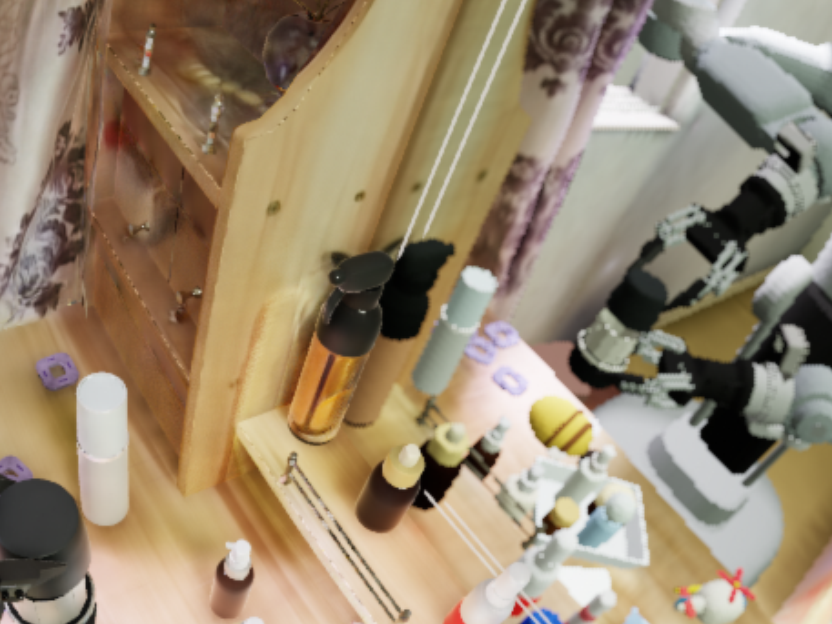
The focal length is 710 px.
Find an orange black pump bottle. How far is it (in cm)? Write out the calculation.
Location: (326, 359)
Endpoints: (312, 338), (369, 354)
Span in the image = √((369 − 312)² + (354 − 338)²) = 59 px
Actual span ≈ 4.8 cm
Depth = focal length × actual span / span in the image = 710 × 4.8 / 59 = 57.8 cm
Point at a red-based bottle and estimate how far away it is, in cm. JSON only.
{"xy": [477, 613], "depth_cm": 51.4}
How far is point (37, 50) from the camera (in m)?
0.472
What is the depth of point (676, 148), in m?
0.347
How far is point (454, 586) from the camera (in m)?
0.593
